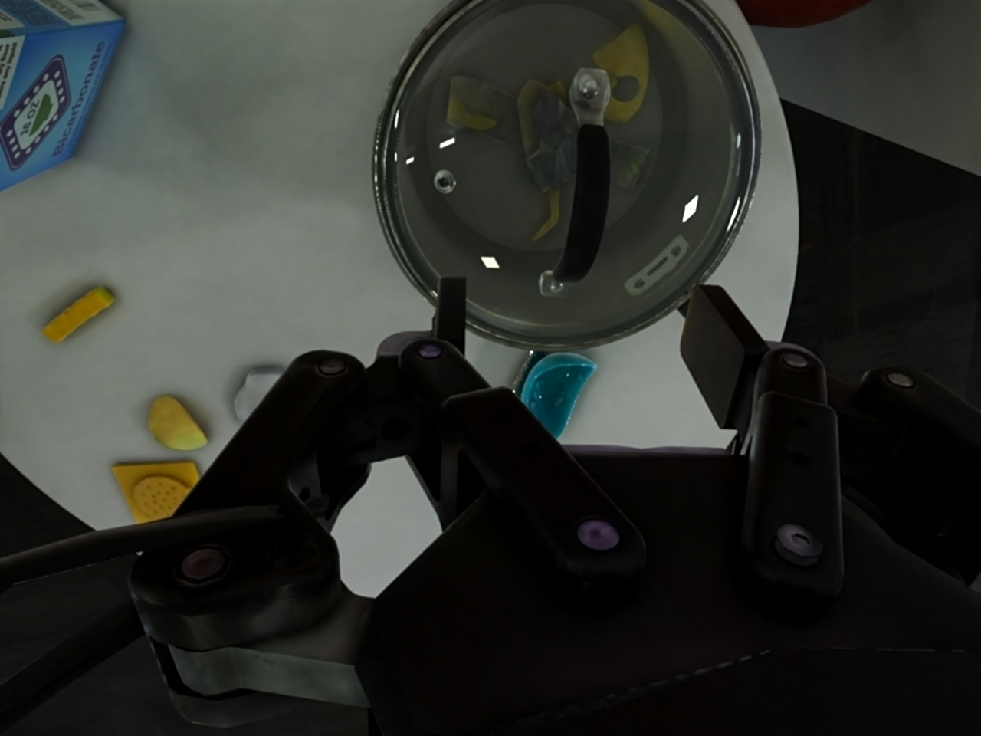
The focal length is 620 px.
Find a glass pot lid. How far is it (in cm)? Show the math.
Pixel: (636, 117)
Opposite edges: (382, 173), (752, 173)
Span in the image = 752 − 382 = 370 px
Actual span ≈ 16.8 cm
Depth = focal length × actual span ÷ span in the image = 620 × 16.8 ÷ 370 = 28.2 cm
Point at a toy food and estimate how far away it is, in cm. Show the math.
Pixel: (166, 428)
Opposite edges: (153, 402), (189, 449)
Span in the image = √((189 − 153)² + (449 − 402)²) = 59 px
Actual span ≈ 4.6 cm
Depth = focal length × actual span ÷ span in the image = 620 × 4.6 ÷ 59 = 48.3 cm
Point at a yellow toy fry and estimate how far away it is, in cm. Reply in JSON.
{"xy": [91, 300], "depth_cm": 40.2}
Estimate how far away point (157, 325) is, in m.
0.43
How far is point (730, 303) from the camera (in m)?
0.15
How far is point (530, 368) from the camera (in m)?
0.44
